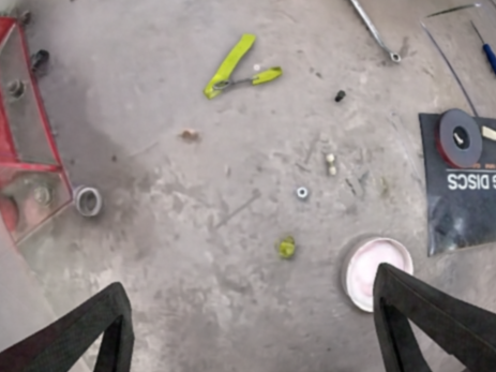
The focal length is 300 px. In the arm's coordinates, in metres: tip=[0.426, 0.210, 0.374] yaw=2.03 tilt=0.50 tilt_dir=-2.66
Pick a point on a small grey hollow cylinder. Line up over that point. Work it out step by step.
Small grey hollow cylinder: at (98, 210)
Spot straight below the gripper: (250, 227)
Gap right in the image ≈ -0.215 m
Gap up in the image ≈ 0.041 m
Image right, in the arm's axes = (cos(yaw), sin(yaw)) = (cos(2.03), sin(2.03)) = (-0.443, 0.896)
Image up, in the arm's axes = (-sin(yaw), cos(yaw)) = (-0.896, -0.443)
Move = gap right × image right + gap up × image up = -0.215 × (-0.443, 0.896) + 0.041 × (-0.896, -0.443) = (0.059, -0.211) m
Goal = tip + move = (0.426, 0.210) + (0.059, -0.211) = (0.485, -0.001) m
Distance to move = √(0.059² + (-0.211)²) = 0.219 m
Already lined up (within 0.02 m)? 0.219 ≥ 0.02, so no
